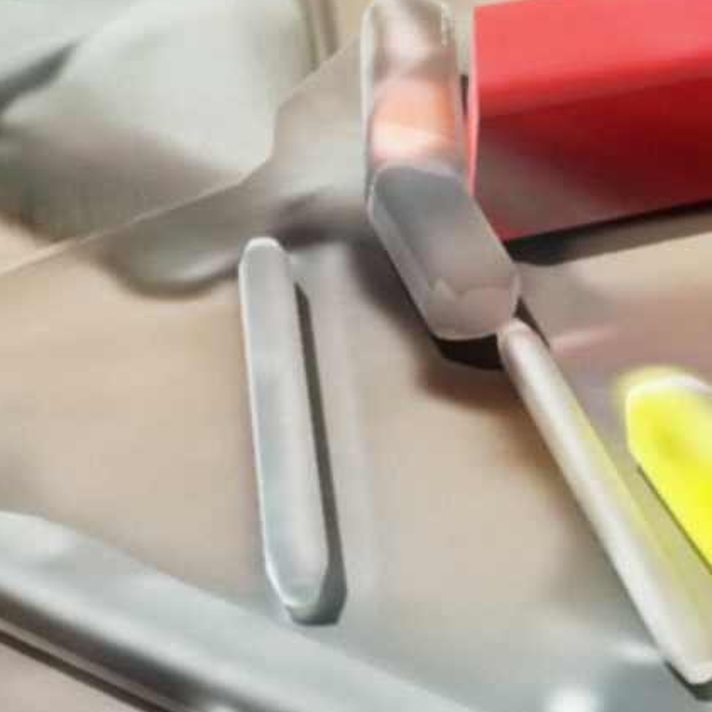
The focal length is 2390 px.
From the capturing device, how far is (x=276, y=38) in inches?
15.52

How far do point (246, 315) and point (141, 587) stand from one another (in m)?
0.059

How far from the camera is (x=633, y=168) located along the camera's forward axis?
379 millimetres

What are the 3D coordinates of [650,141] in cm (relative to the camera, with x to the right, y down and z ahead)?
(4.7, -3.4, 37.7)

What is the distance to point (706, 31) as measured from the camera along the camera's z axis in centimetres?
38.5

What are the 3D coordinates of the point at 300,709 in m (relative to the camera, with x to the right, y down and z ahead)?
(-0.007, 0.042, 0.288)

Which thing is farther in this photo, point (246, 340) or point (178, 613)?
point (246, 340)

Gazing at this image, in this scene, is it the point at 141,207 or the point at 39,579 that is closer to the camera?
the point at 39,579

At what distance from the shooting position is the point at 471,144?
14.98 inches

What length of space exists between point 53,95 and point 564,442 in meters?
0.096

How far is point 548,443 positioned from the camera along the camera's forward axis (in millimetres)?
334

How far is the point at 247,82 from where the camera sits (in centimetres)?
37.6

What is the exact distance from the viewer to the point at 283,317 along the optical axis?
347 millimetres

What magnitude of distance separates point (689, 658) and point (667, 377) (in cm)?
5.5

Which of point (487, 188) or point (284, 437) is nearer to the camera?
point (284, 437)

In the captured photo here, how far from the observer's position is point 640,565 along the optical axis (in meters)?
0.309

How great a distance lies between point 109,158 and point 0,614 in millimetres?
88
